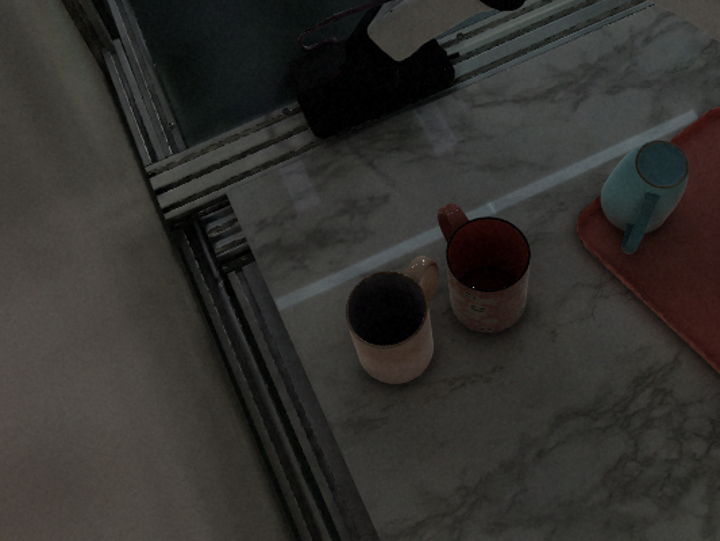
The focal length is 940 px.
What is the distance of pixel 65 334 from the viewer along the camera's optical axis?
46.1 cm

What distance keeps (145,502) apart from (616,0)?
1.020 meters

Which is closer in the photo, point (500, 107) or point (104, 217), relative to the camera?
point (104, 217)

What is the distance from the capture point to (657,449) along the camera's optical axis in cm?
98.1

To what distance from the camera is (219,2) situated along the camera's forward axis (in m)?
1.334

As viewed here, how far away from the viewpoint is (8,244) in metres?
0.434

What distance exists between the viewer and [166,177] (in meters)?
1.211

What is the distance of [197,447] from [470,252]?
45.6 cm

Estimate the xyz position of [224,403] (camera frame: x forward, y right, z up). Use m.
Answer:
(0.988, -0.142, -0.140)

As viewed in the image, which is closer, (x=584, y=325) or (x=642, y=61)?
(x=584, y=325)

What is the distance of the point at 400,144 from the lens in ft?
3.905

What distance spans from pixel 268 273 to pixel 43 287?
67.1 cm

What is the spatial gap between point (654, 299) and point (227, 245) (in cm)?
51.9

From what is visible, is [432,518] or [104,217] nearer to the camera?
[104,217]

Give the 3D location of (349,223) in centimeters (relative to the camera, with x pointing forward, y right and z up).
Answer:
(114.8, -1.3, 5.7)

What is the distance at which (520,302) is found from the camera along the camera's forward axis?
3.332ft

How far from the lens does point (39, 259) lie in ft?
1.573
